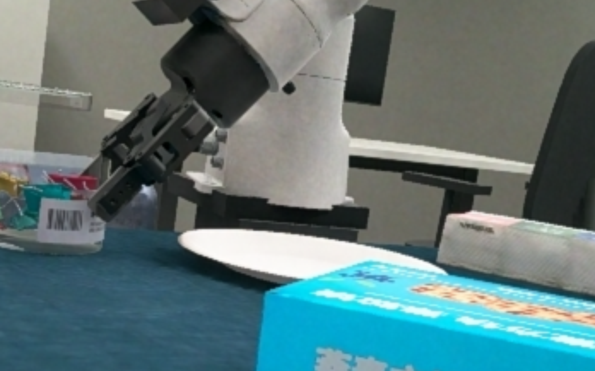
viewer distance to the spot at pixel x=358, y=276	49 cm
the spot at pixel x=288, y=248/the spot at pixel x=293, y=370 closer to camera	the spot at pixel x=293, y=370
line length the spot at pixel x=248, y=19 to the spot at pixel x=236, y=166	37 cm
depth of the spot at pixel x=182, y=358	48 cm
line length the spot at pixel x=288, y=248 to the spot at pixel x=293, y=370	43 cm
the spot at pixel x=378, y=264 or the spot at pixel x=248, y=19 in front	the spot at pixel x=378, y=264
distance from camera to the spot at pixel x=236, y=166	110 cm
